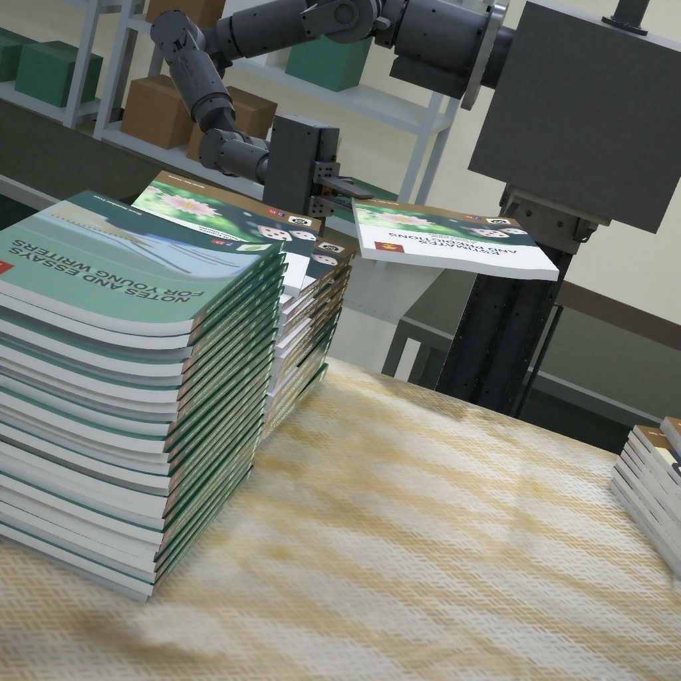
Query: Looking at this photo, what's the depth of point x=300, y=18? Tell me briefly.
Result: Somewhere near 1.80 m.
Query: Can you tell how far the green textbook seen at x=62, y=267 is from the camera? Tell me briefly.
Result: The green textbook seen at x=62, y=267 sits about 1.01 m away.
Query: Need to know if the schoolbook seen at x=102, y=539 is further from the camera than point x=284, y=223.
Result: no
Query: Which is further into the scene, point x=143, y=556 or point x=574, y=182? Tell me briefly.
Result: Point x=574, y=182 is farther.
Query: Which of these two is further from the camera: point x=637, y=6, point x=13, y=385? Tell me briefly.
Result: Point x=637, y=6 sits farther back.
Query: Point x=574, y=182 from the schoolbook seen at x=102, y=539, distance? Tell me briefly.
Result: approx 0.96 m
